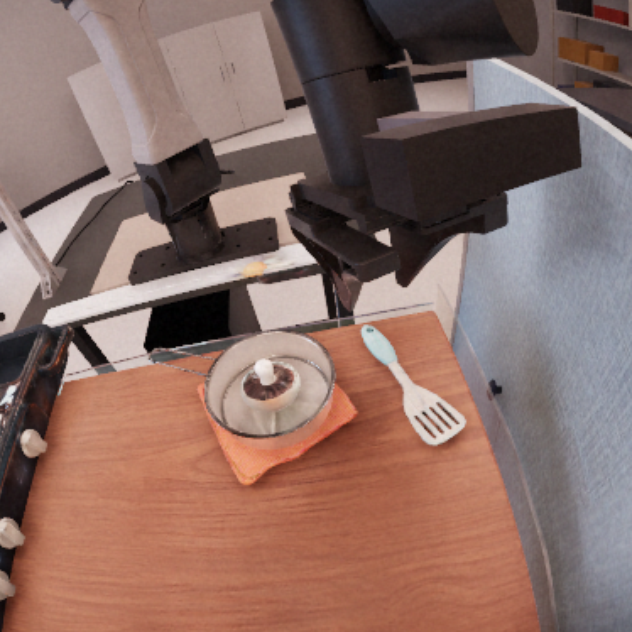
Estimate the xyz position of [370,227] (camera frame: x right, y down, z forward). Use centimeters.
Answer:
(2.5, -3.9, 17.0)

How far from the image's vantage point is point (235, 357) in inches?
12.45

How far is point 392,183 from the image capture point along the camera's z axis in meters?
0.117

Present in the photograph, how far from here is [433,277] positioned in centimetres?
148.7

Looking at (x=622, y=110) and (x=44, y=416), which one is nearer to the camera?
(x=44, y=416)

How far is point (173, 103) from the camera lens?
0.335 meters

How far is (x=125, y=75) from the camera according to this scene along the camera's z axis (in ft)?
0.952

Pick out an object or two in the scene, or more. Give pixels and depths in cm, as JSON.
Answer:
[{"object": "orange cloth", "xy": [247, 465], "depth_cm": 26.5}, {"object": "round silver cookware", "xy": [306, 414], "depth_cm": 28.9}]

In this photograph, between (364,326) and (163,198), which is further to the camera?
(163,198)

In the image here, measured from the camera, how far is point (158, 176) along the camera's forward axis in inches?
14.08

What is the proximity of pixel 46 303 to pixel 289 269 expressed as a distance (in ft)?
1.232

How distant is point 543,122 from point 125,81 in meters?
0.344

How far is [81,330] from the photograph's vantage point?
0.603 metres

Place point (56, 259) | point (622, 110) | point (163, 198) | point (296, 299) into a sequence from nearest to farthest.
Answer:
1. point (163, 198)
2. point (56, 259)
3. point (622, 110)
4. point (296, 299)

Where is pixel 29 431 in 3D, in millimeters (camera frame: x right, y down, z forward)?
(-258, 101, 279)

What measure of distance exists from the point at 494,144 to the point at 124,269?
498 mm

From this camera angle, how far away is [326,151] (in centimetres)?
19.1

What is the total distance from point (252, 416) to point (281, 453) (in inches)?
1.58
